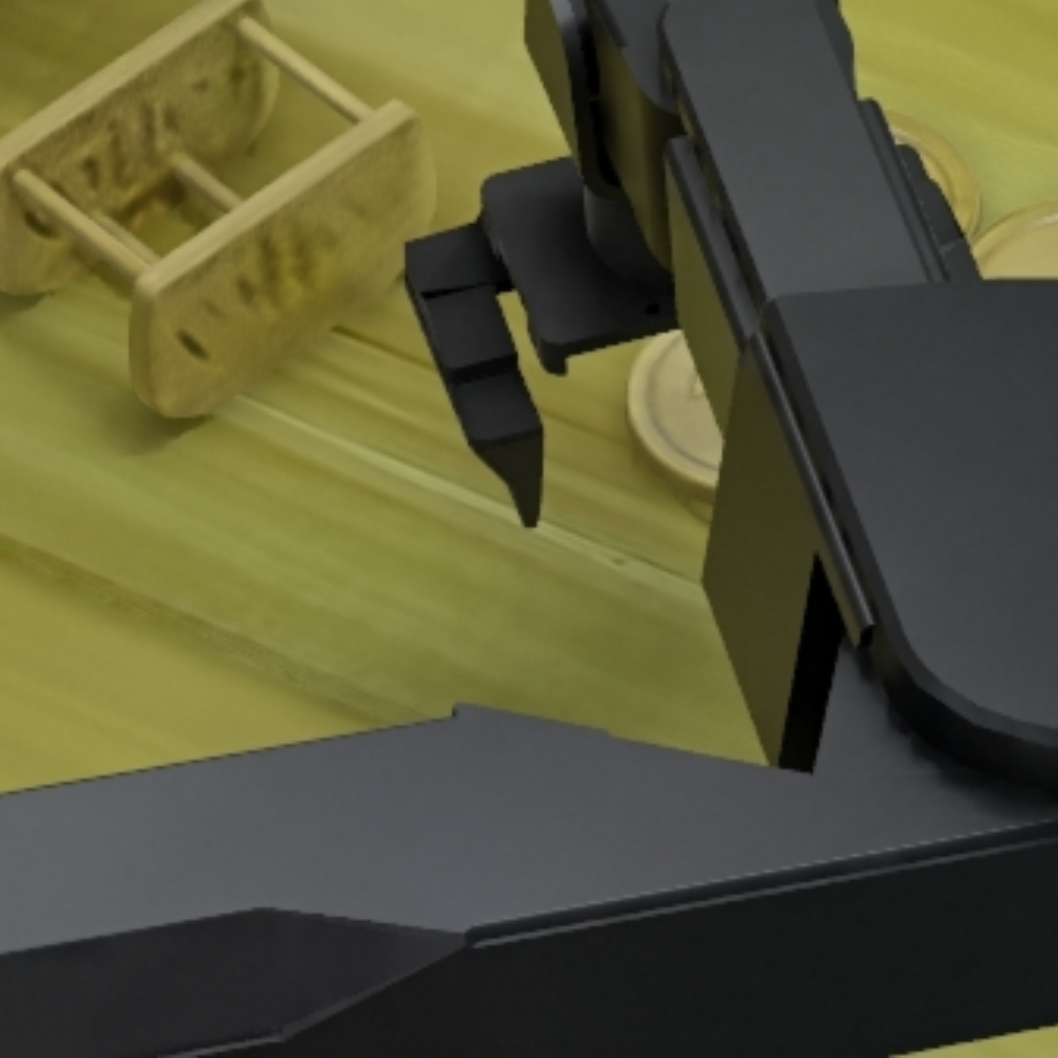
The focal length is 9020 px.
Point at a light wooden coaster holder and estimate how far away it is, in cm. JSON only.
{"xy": [265, 287], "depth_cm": 259.8}
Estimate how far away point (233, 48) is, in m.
2.646
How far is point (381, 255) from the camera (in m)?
2.634
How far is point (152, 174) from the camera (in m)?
2.649
